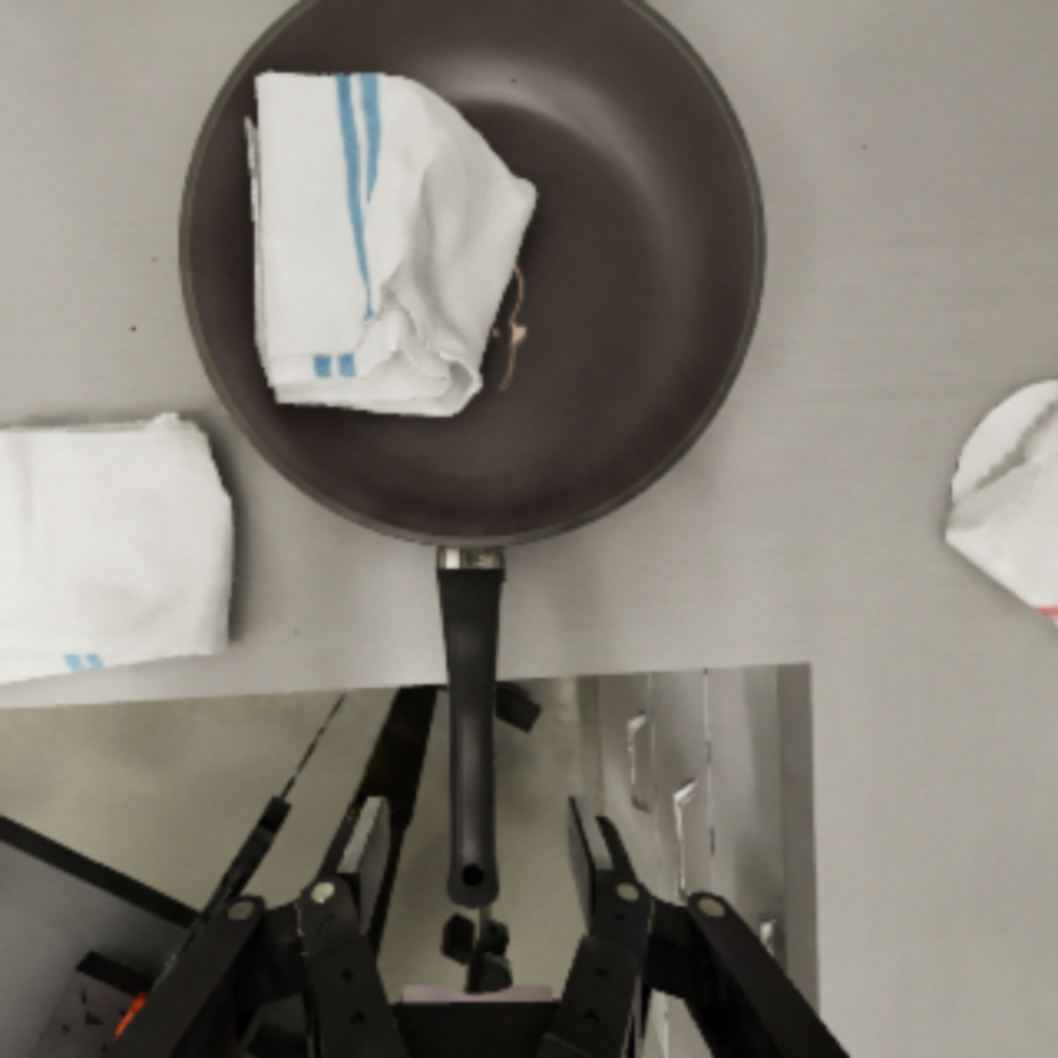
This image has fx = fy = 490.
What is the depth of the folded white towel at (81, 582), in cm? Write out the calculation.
Actual size ≈ 15.6 cm
Edges: (69, 426), (89, 667)
Apparent size = √((89 − 69)² + (667 − 426)²) = 242 px
Depth = focal length × actual size / apparent size = 490 × 15.6 / 242 = 31.6 cm
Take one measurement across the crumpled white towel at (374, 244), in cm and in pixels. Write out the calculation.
Actual size ≈ 14.7 cm
Edges: (255, 244), (519, 244)
Apparent size = 519 − 255 = 264 px
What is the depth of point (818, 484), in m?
0.325
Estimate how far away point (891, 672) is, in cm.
33.2
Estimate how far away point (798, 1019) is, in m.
0.092
